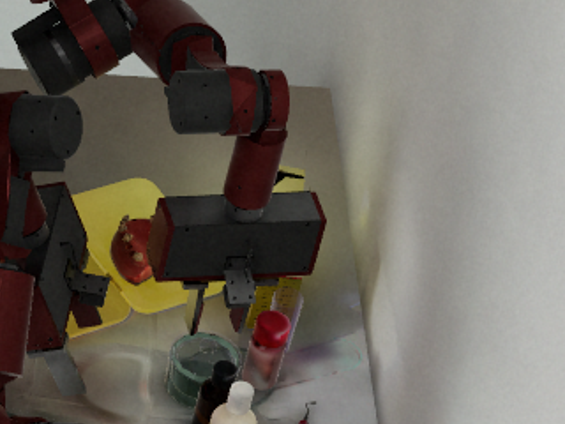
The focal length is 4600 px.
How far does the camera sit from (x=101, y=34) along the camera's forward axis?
4.55 m

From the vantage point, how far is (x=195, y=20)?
4442 mm

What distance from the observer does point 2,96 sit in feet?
14.05

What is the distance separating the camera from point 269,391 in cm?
459.8

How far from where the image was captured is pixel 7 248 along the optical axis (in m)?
4.26

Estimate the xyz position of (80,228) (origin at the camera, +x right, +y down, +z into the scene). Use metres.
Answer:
(-0.197, 0.016, 4.477)

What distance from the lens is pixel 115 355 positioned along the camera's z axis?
4.59 m

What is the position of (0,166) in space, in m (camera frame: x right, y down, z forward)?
(-0.262, -0.042, 4.282)

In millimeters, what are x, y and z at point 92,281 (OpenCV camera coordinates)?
(-183, 67, 4430)

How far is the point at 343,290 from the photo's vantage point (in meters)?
4.73

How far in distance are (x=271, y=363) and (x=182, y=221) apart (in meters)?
0.24

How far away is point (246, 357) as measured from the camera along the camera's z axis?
4587mm

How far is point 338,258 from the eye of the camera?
4.76 m
